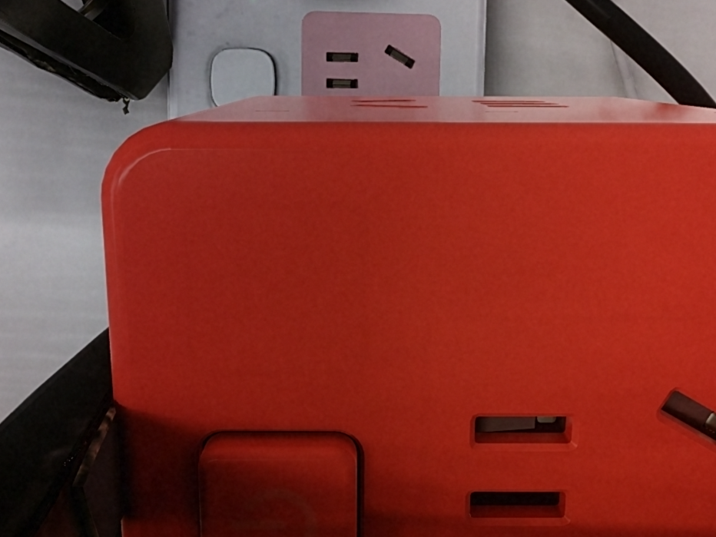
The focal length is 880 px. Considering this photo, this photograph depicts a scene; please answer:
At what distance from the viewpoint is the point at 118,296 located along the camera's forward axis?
0.215 ft

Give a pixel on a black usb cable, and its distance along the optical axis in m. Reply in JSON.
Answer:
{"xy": [699, 97], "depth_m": 0.112}

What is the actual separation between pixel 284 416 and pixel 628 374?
0.087 ft

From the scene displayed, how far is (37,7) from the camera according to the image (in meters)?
0.17

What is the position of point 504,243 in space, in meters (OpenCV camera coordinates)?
(0.011, -0.002, 0.064)

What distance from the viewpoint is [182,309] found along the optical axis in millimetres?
66

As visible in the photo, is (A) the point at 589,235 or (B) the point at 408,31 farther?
(B) the point at 408,31

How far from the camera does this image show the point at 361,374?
67 millimetres

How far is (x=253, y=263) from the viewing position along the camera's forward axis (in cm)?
6.5

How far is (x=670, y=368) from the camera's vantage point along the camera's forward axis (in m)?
0.07

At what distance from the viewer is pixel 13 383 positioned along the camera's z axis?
0.25m

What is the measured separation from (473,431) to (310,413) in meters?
0.01

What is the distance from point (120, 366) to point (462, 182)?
29mm

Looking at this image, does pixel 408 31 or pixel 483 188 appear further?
pixel 408 31

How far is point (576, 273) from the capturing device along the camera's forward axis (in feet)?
0.21

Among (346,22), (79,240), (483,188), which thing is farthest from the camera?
(79,240)

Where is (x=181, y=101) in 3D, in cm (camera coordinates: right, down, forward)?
(-4.3, -4.0, 21.2)
